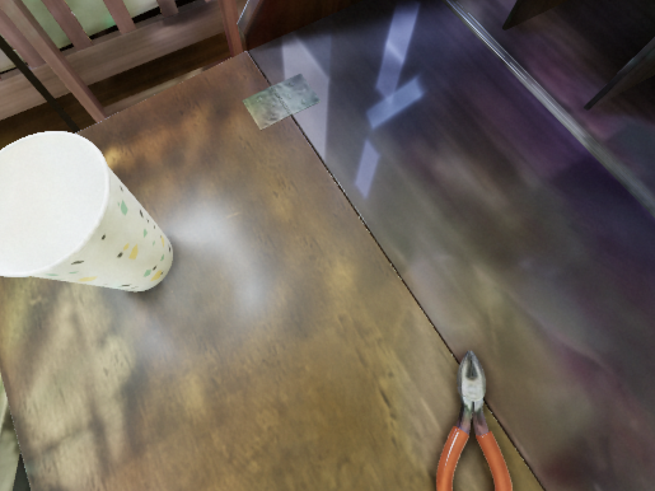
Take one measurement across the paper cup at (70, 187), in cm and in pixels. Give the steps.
Real span ≈ 8.6 cm
Edge pixels: (60, 279), (77, 134)
Apparent span = √((77 − 60)² + (279 − 134)²) = 146 px
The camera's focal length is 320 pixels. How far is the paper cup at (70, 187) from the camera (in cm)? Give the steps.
Distance from the camera = focal length × real span ÷ apparent span = 320 × 8.6 ÷ 146 = 18.8 cm
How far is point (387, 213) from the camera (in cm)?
28.9
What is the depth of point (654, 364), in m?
0.247
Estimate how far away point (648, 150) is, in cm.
29.4
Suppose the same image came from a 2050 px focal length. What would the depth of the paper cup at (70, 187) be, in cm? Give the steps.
Distance from the camera = focal length × real span ÷ apparent span = 2050 × 8.6 ÷ 146 = 120.8 cm
